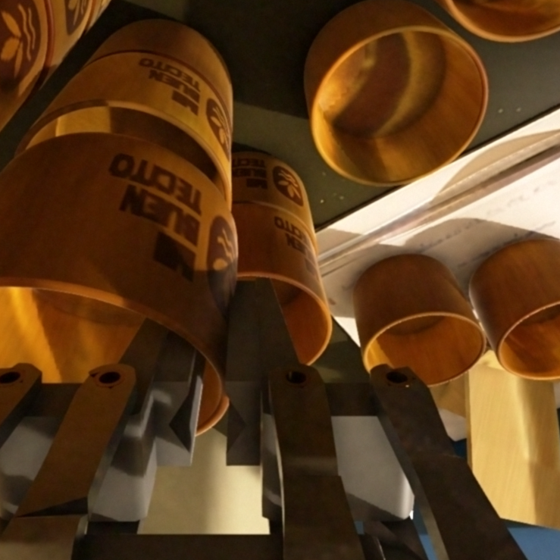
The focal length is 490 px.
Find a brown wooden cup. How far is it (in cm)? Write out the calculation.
Position in the image: (401, 330)
Opposite edges: (405, 253), (431, 386)
Size in pixels = √((431 - 405)² + (386 - 253)²) = 136 px
Actual size ≈ 9.9 cm
Distance from the camera = focal length · actual size / size in pixels = 490 · 9.9 / 136 = 35.7 cm
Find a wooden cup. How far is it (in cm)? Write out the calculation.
Position in the image: (390, 87)
Opposite edges: (315, 37), (460, 153)
Size in pixels = √((460 - 315)² + (153 - 37)²) = 186 px
Actual size ≈ 9.6 cm
Distance from the camera = focal length · actual size / size in pixels = 490 · 9.6 / 186 = 25.3 cm
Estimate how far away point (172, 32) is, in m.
0.248
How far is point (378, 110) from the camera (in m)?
0.288
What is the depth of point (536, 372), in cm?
35.2
